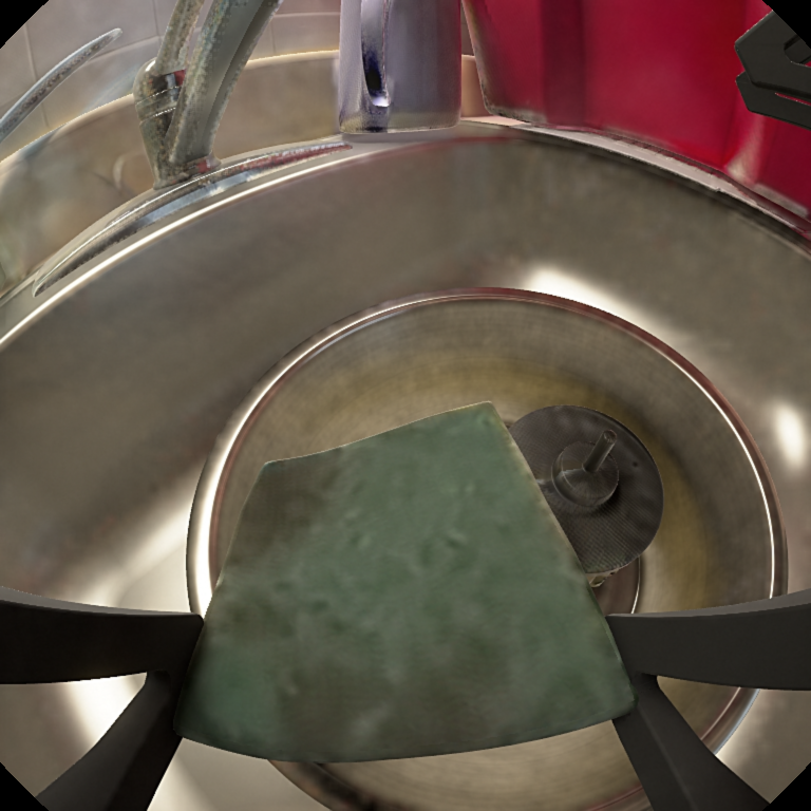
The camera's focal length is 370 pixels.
Depth of the sink faucet seen at (x=162, y=79) from the viewer, in centimeters? Roughly is fine. Format: JSON -> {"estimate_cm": 12}
Where does the sink faucet seen at (x=162, y=79) sit, left or right, with respect to the gripper? Format: JSON -> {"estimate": "left"}
In the camera on the hand, the sink faucet seen at (x=162, y=79) is how much up or down from the gripper center line, in centimeters? Roughly is fine. Format: JSON Positive means up. -> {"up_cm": 24}
